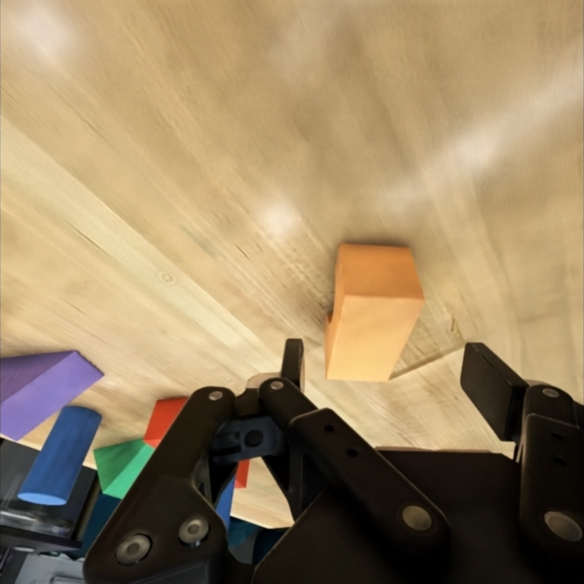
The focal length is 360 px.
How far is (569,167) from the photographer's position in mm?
153

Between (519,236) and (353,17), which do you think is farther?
(519,236)

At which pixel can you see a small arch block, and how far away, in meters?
(368,331), 0.179 meters

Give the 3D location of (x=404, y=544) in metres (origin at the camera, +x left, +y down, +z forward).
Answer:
(-0.019, 0.042, 0.060)

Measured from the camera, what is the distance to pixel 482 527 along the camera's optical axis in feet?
0.226

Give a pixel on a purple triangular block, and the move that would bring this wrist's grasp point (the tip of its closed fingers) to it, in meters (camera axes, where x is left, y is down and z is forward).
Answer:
(46, 384), offset (0.224, 0.042, 0.105)

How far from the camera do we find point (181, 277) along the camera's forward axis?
213mm

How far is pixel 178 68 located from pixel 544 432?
16.1 cm

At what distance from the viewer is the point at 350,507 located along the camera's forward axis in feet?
0.235

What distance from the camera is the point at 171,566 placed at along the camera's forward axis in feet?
0.197

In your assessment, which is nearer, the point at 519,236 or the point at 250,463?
the point at 519,236

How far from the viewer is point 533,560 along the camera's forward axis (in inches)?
2.43

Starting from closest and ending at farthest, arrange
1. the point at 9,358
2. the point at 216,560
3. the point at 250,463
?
1. the point at 216,560
2. the point at 9,358
3. the point at 250,463

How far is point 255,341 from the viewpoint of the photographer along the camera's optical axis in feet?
0.842

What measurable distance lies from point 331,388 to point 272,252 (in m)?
0.155

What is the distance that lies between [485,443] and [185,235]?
371 mm

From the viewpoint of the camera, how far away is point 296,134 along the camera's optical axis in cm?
14.8

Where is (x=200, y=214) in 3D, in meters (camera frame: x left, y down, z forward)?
(0.046, -0.039, 0.179)

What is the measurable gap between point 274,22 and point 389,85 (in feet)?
0.152

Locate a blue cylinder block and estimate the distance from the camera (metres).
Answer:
[69, 433], 0.331 metres
